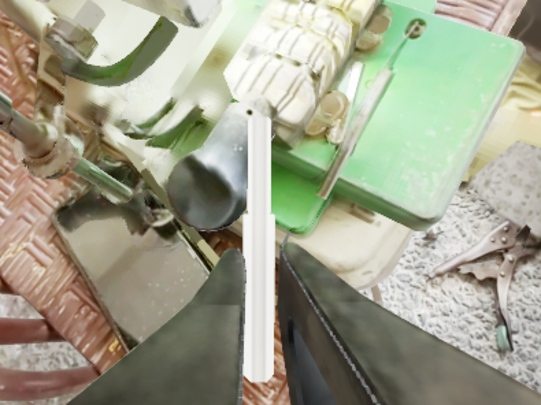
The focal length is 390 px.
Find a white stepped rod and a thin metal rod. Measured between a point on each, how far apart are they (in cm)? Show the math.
White stepped rod: pixel (254, 233), depth ≈ 9.5 cm
Thin metal rod: pixel (375, 97), depth ≈ 19.9 cm
Gap across the image ≈ 8.9 cm
Depth gap = 19.9 - 9.5 = 10.4 cm
Straight-line distance = sqrt(gap across the image^2 + depth gap^2) = sqrt(8.9^2 + 10.4^2) = 13.7 cm
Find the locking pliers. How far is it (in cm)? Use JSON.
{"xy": [518, 244], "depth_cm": 56.6}
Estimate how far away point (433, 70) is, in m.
0.20
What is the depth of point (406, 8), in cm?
21.4
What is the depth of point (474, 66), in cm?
19.7
